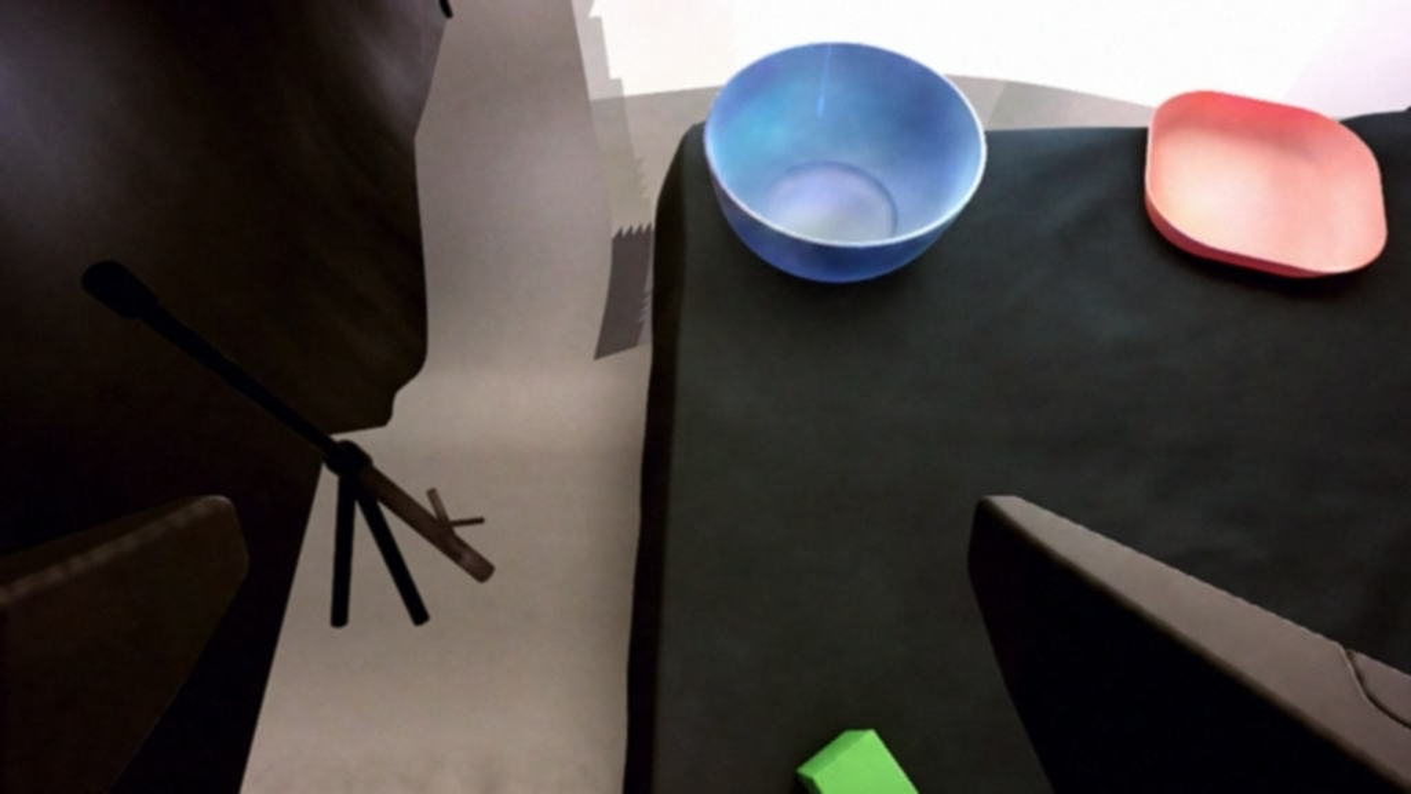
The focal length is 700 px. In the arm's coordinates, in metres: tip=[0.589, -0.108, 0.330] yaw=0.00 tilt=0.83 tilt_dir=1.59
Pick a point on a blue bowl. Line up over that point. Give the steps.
Blue bowl: pixel (842, 167)
Where the gripper would land: (688, 685)
Gap right in the image ≈ 0.096 m
Gap up in the image ≈ 0.306 m
Image right, in the arm's axes = (cos(yaw), sin(yaw)) = (cos(0.00), sin(0.00)) = (1.000, 0.000)
Image up, in the arm's axes = (-sin(yaw), cos(yaw)) = (0.000, 1.000)
Move = gap right · image right + gap up · image up = 0.096 · (1.000, 0.000) + 0.306 · (0.000, 1.000) = (0.096, 0.306) m
New position = tip + move = (0.589, -0.108) + (0.096, 0.306) = (0.685, 0.198) m
Length of the move = √(0.096² + 0.306²) = 0.321 m
Lined up already (within 0.02 m)? 0.321 ≥ 0.02, so no
